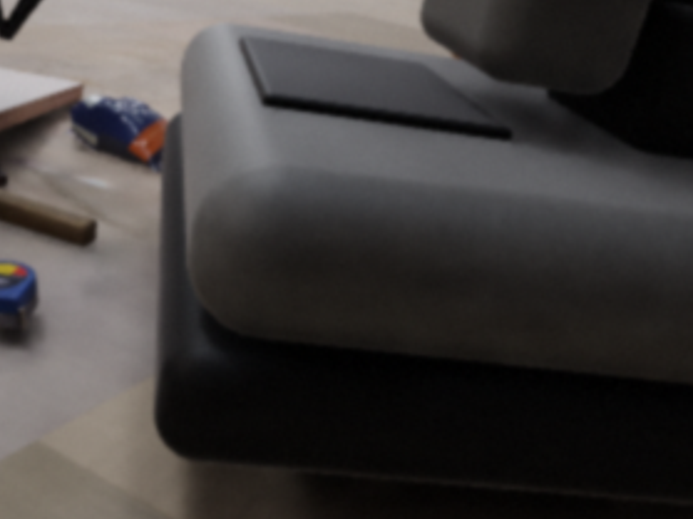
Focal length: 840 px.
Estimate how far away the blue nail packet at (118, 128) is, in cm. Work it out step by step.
True size ≈ 8.1 cm
Endpoints: (109, 158), (129, 97)
Size in the image = √((129 − 109)² + (158 − 97)²) = 64 px
Distance = focal length × true size ÷ size in the image = 840 × 8.1 ÷ 64 = 106.3 cm
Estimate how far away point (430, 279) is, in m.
0.38
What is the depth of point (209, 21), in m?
2.10
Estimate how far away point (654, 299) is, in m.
0.40
